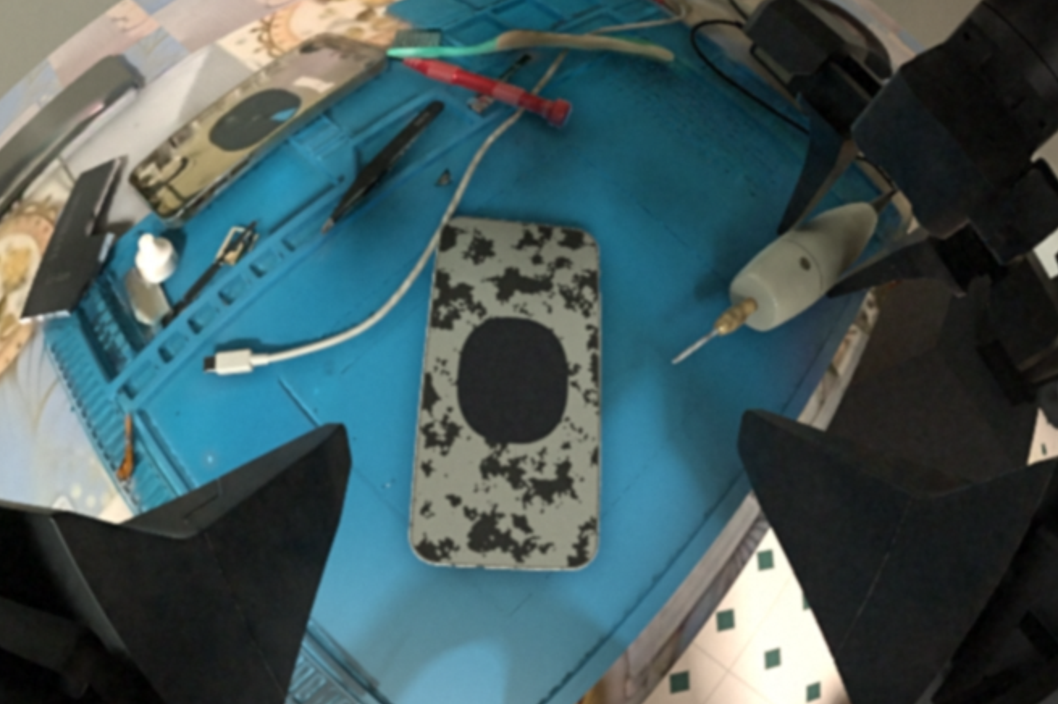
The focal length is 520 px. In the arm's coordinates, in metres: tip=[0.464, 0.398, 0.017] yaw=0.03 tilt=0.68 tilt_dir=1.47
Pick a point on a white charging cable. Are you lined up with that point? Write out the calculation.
White charging cable: at (222, 365)
Spot straight below the gripper: (506, 479)
Offset right in the picture ≈ -0.116 m
Offset up in the picture ≈ 0.044 m
Picture right, in the arm's axes = (cos(yaw), sin(yaw)) = (cos(0.03), sin(0.03)) = (1.000, 0.030)
Picture up, in the arm's axes = (-sin(yaw), cos(yaw)) = (-0.030, 1.000)
Move = offset right * picture right + offset up * picture up = -0.116 * (1.000, 0.030) + 0.044 * (-0.030, 1.000) = (-0.117, 0.041) m
New position = tip + move = (0.464, 0.398) + (-0.117, 0.041) = (0.347, 0.439) m
Length of the move = sqrt((-0.117)^2 + 0.041^2) = 0.124 m
Lined up (within 0.02 m)? 0.124 >= 0.02, so no
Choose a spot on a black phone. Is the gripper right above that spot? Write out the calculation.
Black phone: at (28, 157)
Spot straight below the gripper: (506, 479)
Offset right in the picture ≈ -0.310 m
Offset up in the picture ≈ 0.191 m
Picture right, in the arm's axes = (cos(yaw), sin(yaw)) = (cos(0.03), sin(0.03)) = (1.000, 0.030)
Picture up, in the arm's axes = (-sin(yaw), cos(yaw)) = (-0.030, 1.000)
Move = offset right * picture right + offset up * picture up = -0.310 * (1.000, 0.030) + 0.191 * (-0.030, 1.000) = (-0.316, 0.182) m
New position = tip + move = (0.464, 0.398) + (-0.316, 0.182) = (0.148, 0.580) m
Length of the move = sqrt((-0.316)^2 + 0.182^2) = 0.365 m
Lined up (within 0.02 m)? 0.365 >= 0.02, so no
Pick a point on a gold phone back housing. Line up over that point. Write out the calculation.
Gold phone back housing: at (320, 76)
Spot straight below the gripper: (506, 479)
Offset right in the picture ≈ -0.099 m
Offset up in the picture ≈ 0.217 m
Picture right, in the arm's axes = (cos(yaw), sin(yaw)) = (cos(0.03), sin(0.03)) = (1.000, 0.030)
Picture up, in the arm's axes = (-sin(yaw), cos(yaw)) = (-0.030, 1.000)
Move = offset right * picture right + offset up * picture up = -0.099 * (1.000, 0.030) + 0.217 * (-0.030, 1.000) = (-0.106, 0.214) m
New position = tip + move = (0.464, 0.398) + (-0.106, 0.214) = (0.358, 0.612) m
Length of the move = sqrt((-0.106)^2 + 0.214^2) = 0.239 m
Lined up before the move (within 0.02 m)? 0.239 >= 0.02, so no
